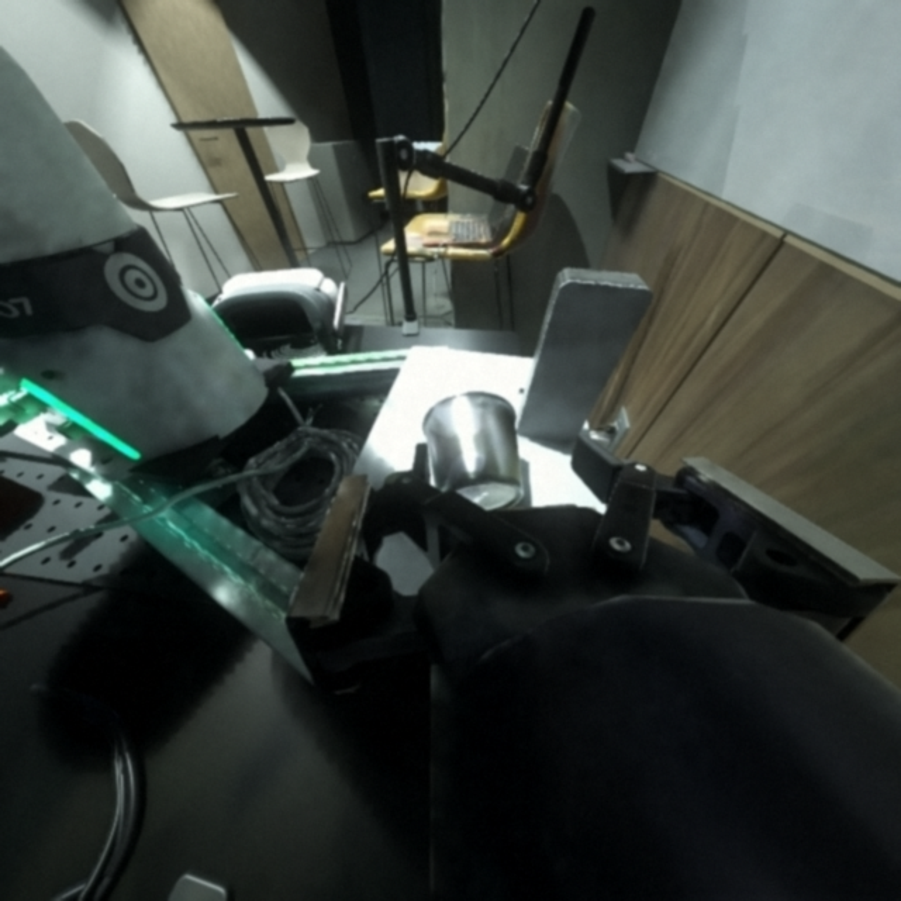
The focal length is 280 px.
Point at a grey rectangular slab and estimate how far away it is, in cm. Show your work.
Position in the image: (561, 368)
Endpoints: (560, 441), (609, 272)
Apparent size = √((609 - 560)² + (441 - 272)²) = 176 px
Physical size ≈ 12.8 cm
Depth = focal length · physical size / apparent size = 280 · 12.8 / 176 = 20.4 cm
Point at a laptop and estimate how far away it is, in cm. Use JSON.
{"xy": [486, 227], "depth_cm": 92.1}
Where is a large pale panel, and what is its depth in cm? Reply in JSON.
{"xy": [693, 92], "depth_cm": 57.9}
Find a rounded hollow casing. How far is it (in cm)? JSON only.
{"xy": [301, 292], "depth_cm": 40.5}
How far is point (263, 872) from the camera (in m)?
0.139
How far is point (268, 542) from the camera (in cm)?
22.7
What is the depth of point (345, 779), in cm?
15.8
